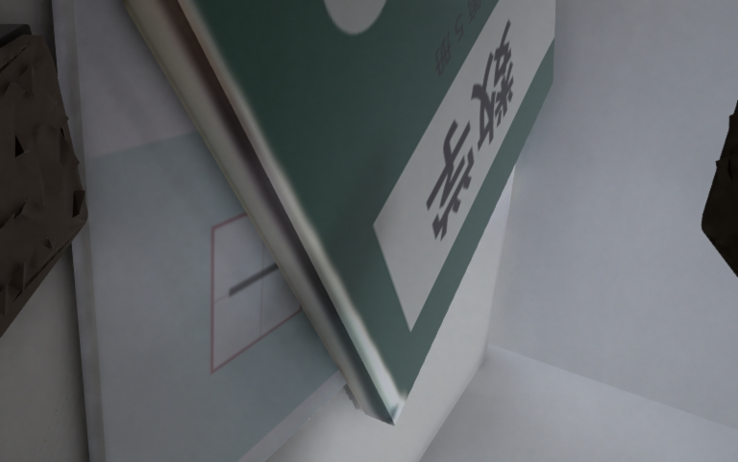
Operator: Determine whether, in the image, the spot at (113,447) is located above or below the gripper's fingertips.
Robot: The spot at (113,447) appears below the gripper's fingertips in the image.
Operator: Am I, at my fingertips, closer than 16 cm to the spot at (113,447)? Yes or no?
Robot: Yes
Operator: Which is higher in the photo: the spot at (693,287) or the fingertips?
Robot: The fingertips are higher in the photo.
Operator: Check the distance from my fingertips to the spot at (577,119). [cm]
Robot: About 30.8 cm straight-line.
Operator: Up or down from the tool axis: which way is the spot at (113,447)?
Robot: For pointing at the spot at (113,447), the required vertical shift in the tool frame is down.
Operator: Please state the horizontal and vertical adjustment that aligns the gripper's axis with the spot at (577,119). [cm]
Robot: Aligning the claw with the spot at (577,119) in the end effector's frame takes 10.3 cm right and 10.7 cm down.
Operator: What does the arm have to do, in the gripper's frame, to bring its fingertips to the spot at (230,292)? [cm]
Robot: Should be 3.6 cm left, 6.1 cm down and 4.9 cm forward.
